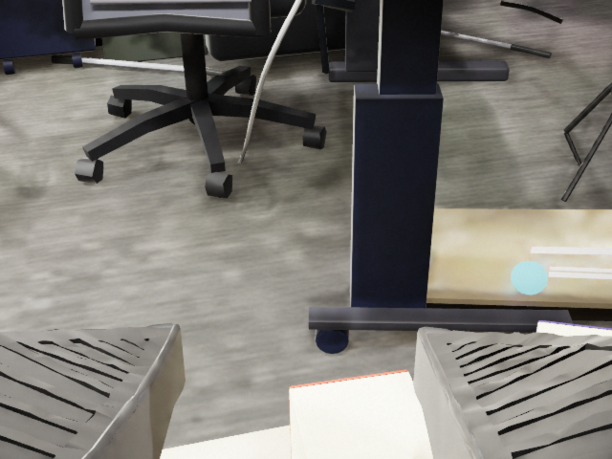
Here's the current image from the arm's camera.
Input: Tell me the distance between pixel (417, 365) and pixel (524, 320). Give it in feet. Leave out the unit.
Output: 4.6
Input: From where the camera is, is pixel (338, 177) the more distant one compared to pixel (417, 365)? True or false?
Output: True
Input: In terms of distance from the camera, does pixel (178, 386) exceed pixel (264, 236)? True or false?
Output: False
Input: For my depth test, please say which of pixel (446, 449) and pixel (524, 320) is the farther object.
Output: pixel (524, 320)
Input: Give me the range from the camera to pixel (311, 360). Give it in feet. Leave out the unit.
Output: 5.1
